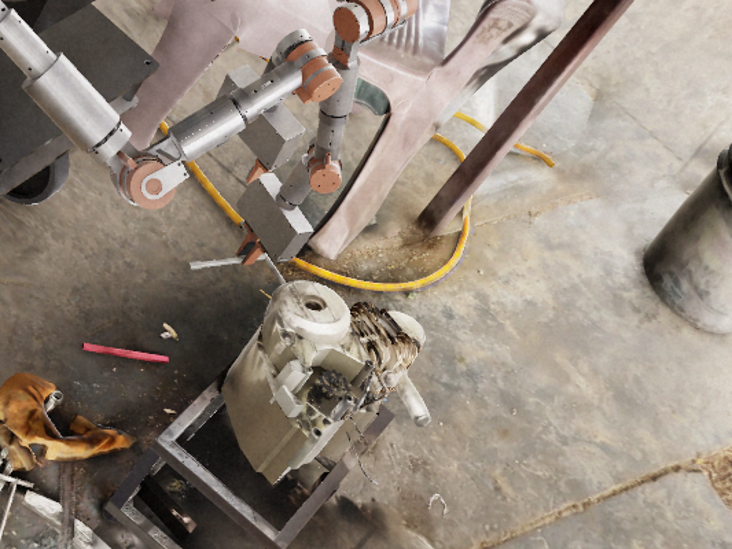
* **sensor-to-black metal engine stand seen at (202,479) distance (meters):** 3.1
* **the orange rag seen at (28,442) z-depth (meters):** 3.2
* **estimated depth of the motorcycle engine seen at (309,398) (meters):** 3.1
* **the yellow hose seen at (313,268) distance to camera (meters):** 3.9
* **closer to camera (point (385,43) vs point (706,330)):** point (385,43)
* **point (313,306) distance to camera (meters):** 3.1
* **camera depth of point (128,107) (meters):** 3.4
